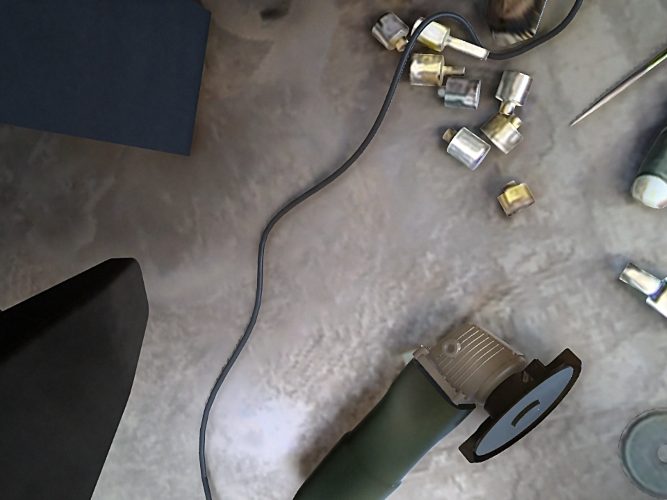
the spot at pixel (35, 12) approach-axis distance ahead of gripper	384 mm
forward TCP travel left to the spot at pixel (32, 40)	378 mm
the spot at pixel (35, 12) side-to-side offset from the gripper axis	221 mm to the left
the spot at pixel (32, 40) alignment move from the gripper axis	224 mm to the left; 35 mm down
